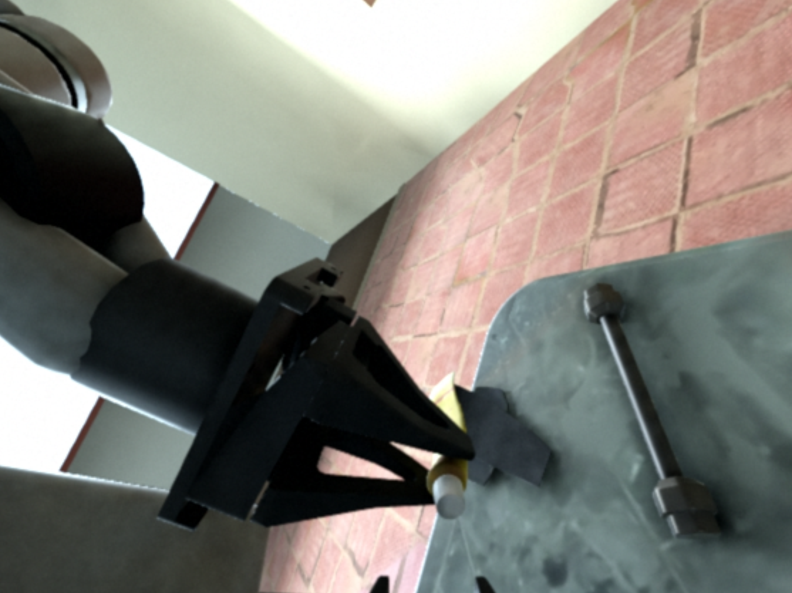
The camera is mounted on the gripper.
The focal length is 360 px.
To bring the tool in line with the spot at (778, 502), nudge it right.
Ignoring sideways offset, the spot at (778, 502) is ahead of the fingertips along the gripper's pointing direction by three centimetres.
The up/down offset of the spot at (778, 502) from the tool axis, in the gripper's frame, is one centimetre up.
